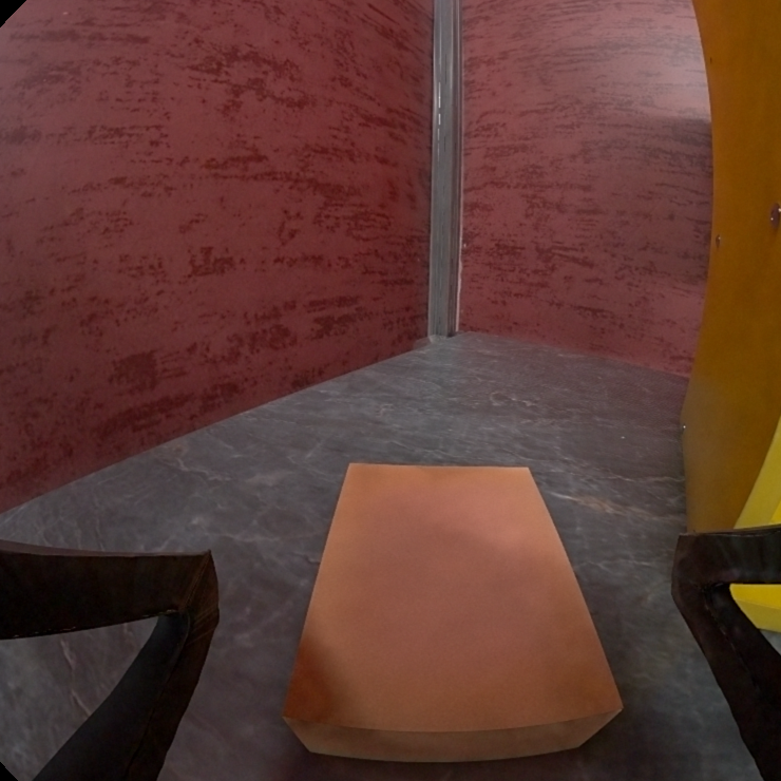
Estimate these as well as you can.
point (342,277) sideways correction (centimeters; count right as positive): -8.4
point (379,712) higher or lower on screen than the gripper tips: lower
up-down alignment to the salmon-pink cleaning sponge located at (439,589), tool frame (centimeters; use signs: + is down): 1.4
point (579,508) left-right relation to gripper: right
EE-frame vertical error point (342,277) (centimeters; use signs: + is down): -15.3
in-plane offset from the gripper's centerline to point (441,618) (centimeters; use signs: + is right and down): [-0.2, 1.7]
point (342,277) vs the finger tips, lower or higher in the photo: higher
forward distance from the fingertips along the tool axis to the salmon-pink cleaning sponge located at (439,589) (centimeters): 2.7
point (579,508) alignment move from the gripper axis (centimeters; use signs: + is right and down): [7.1, 2.0]
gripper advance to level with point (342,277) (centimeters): 33.6
